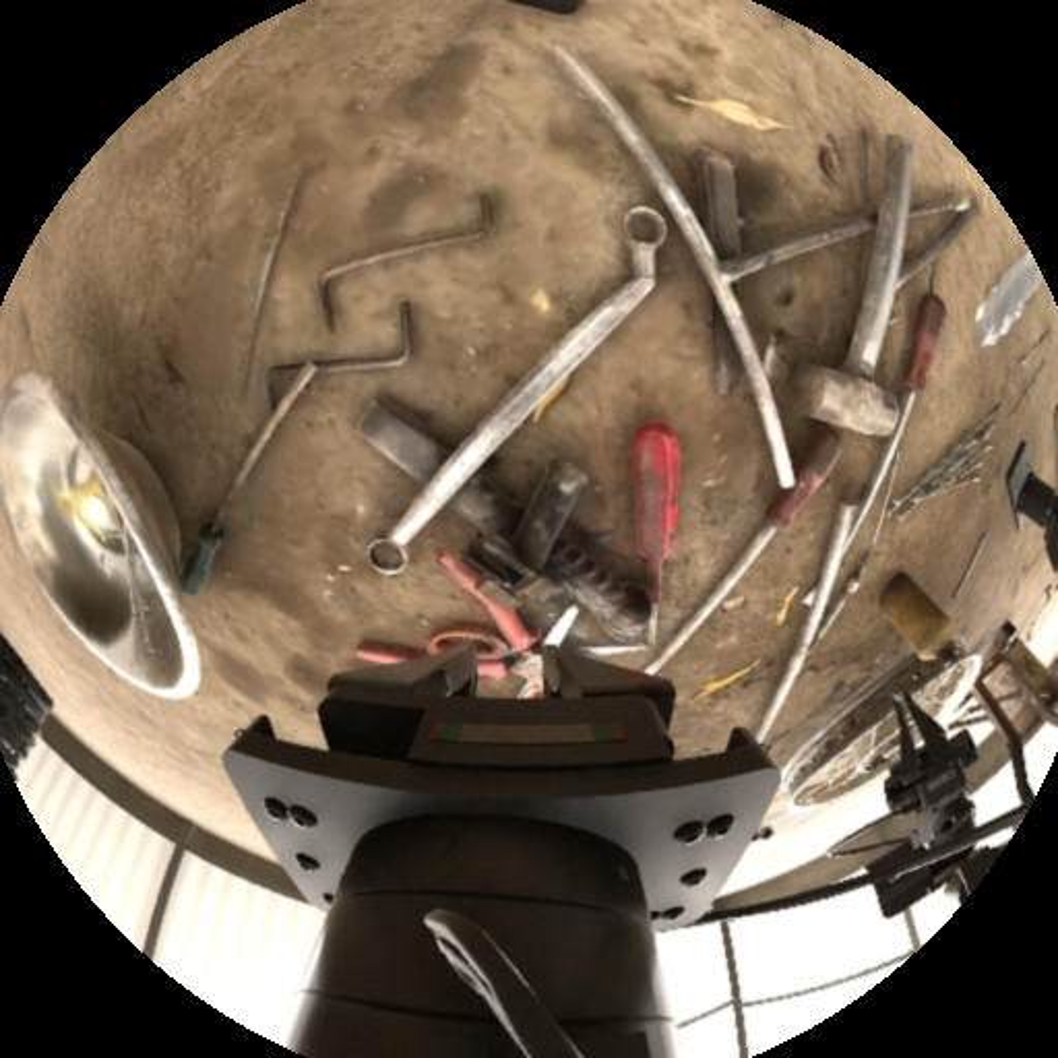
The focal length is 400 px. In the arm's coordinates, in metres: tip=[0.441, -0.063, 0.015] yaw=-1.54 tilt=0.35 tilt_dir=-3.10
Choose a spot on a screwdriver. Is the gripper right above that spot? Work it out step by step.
Screwdriver: at (199, 554)
Spot straight below the gripper: (516, 550)
Offset right in the picture ≈ -0.273 m
Offset up in the picture ≈ -0.024 m
Picture right, in the arm's axes = (cos(yaw), sin(yaw)) = (cos(-1.54), sin(-1.54)) = (0.031, -1.000)
Picture up, in the arm's axes = (-sin(yaw), cos(yaw)) = (1.000, 0.031)
Move = offset right × picture right + offset up × picture up = -0.273 × (0.031, -1.000) + (-0.024) × (1.000, 0.031) = (-0.032, 0.272) m
New position = tip + move = (0.441, -0.063) + (-0.032, 0.272) = (0.409, 0.209) m
Length of the move = √((-0.032)² + 0.272²) = 0.274 m
Lined up (within 0.02 m)? 0.274 ≥ 0.02, so no
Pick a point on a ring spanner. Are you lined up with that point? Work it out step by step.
Ring spanner: at (585, 329)
Spot straight below the gripper: (516, 550)
Offset right in the picture ≈ 0.037 m
Offset up in the picture ≈ 0.119 m
Picture right, in the arm's axes = (cos(yaw), sin(yaw)) = (cos(-1.54), sin(-1.54)) = (0.031, -1.000)
Picture up, in the arm's axes = (-sin(yaw), cos(yaw)) = (1.000, 0.031)
Move = offset right × picture right + offset up × picture up = 0.037 × (0.031, -1.000) + 0.119 × (1.000, 0.031) = (0.120, -0.033) m
New position = tip + move = (0.441, -0.063) + (0.120, -0.033) = (0.561, -0.096) m
Length of the move = √(0.120² + (-0.033)²) = 0.124 m
Lined up (within 0.02 m)? 0.124 ≥ 0.02, so no
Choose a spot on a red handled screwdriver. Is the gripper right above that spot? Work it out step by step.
Red handled screwdriver: at (924, 346)
Spot straight below the gripper: (516, 550)
Offset right in the picture ≈ 0.316 m
Offset up in the picture ≈ 0.161 m
Picture right, in the arm's axes = (cos(yaw), sin(yaw)) = (cos(-1.54), sin(-1.54)) = (0.031, -1.000)
Picture up, in the arm's axes = (-sin(yaw), cos(yaw)) = (1.000, 0.031)
Move = offset right × picture right + offset up × picture up = 0.316 × (0.031, -1.000) + 0.161 × (1.000, 0.031) = (0.171, -0.311) m
New position = tip + move = (0.441, -0.063) + (0.171, -0.311) = (0.612, -0.374) m
Length of the move = √(0.171² + (-0.311)²) = 0.355 m
Lined up (within 0.02 m)? 0.355 ≥ 0.02, so no
